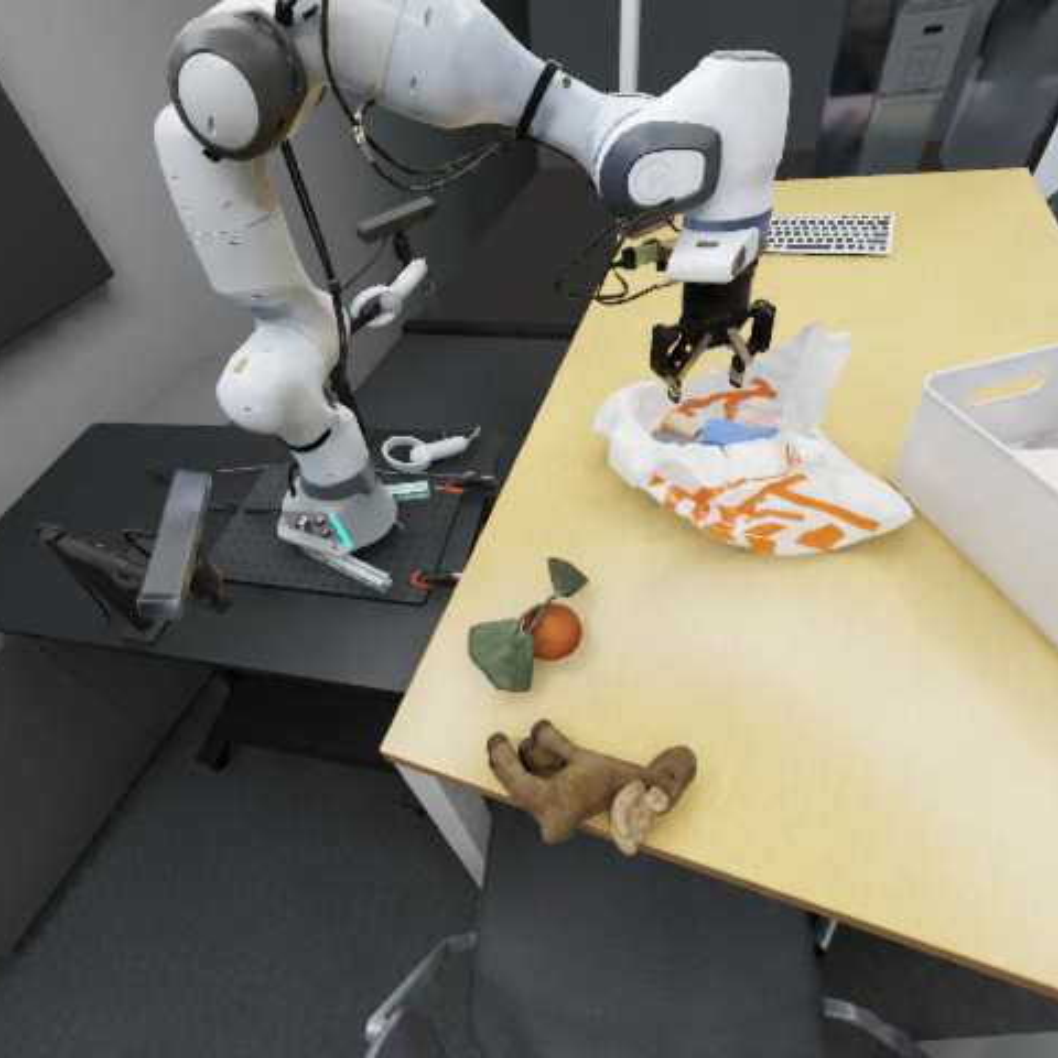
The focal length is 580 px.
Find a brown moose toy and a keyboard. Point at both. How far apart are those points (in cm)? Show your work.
Brown moose toy: pixel (638, 787), depth ≈ 58.0 cm
Keyboard: pixel (867, 243), depth ≈ 131.3 cm
Offset in the image plane ≈ 116.7 cm
Depth offset = 131.3 − 58.0 = 73.3 cm
Straight-line distance = √(offset in the image plane² + depth offset²) = √(116.7² + 73.3²) = 137.8 cm
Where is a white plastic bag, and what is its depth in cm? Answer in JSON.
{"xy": [807, 474], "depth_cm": 76.4}
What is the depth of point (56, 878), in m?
1.589
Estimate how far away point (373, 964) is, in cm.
140.2
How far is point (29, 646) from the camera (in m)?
1.424
